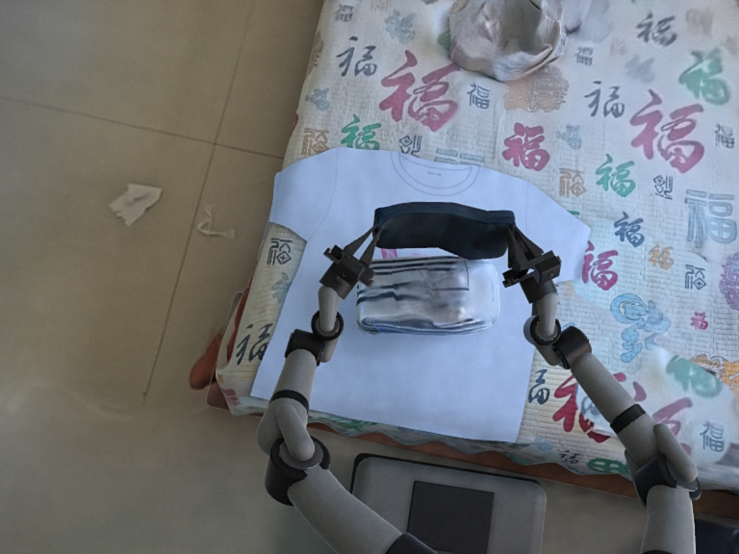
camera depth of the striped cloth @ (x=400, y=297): 1.47 m
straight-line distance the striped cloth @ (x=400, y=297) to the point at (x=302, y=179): 0.40 m
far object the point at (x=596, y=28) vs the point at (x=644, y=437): the point at (x=596, y=28)
